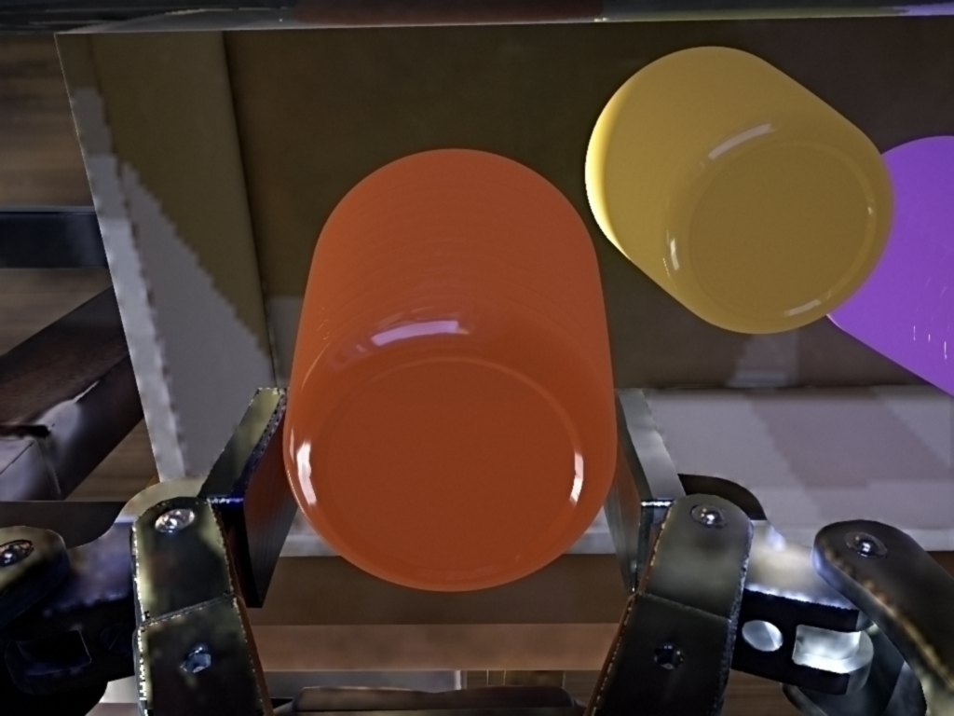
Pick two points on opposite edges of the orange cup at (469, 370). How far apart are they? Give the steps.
True size ≈ 5.4 cm
Edge pixels: (291, 370), (612, 370)
Size in pixels = 612 − 291 = 321 px
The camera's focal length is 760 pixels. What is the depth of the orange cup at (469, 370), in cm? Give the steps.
Depth = focal length × true size ÷ size in pixels = 760 × 5.4 ÷ 321 = 12.8 cm
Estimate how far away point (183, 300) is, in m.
0.21
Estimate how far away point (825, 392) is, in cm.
29.1
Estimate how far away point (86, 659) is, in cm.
10.3
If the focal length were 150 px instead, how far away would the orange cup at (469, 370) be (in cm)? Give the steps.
Depth = focal length × true size ÷ size in pixels = 150 × 5.4 ÷ 321 = 2.5 cm
